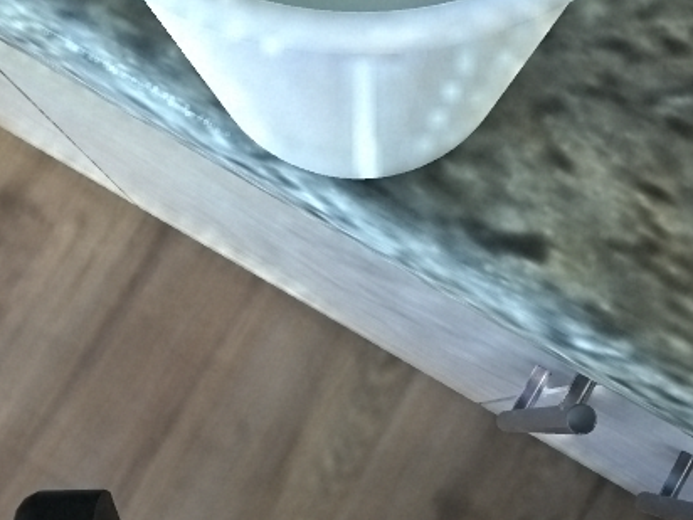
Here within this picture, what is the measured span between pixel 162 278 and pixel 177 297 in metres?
0.024

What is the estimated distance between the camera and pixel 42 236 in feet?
3.590

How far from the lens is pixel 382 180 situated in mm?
218

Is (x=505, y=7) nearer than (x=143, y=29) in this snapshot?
Yes

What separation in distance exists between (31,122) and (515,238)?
659mm

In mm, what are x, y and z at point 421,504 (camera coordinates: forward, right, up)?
(1050, 73, -236)

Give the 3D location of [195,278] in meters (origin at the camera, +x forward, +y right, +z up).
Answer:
(1.086, -0.149, -0.018)

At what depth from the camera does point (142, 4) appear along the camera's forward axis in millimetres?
224

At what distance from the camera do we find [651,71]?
22.1 cm

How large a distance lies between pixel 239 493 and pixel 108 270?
255 millimetres

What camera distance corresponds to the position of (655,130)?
219mm

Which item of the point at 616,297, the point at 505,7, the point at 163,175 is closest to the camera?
the point at 505,7

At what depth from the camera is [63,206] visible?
43.25 inches

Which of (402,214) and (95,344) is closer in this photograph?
(402,214)

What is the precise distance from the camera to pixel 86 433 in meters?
1.064

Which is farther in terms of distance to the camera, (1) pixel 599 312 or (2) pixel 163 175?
(2) pixel 163 175

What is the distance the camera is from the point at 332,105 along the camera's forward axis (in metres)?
0.152

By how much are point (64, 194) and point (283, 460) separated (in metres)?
0.343

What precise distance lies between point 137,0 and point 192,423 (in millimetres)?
873

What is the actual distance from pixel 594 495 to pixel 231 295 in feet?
1.337

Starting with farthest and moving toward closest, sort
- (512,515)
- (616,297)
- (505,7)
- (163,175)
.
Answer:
(512,515) > (163,175) > (616,297) > (505,7)

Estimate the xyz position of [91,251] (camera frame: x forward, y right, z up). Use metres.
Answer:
(1.091, -0.252, 0.008)

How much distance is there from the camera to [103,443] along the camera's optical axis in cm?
106.3
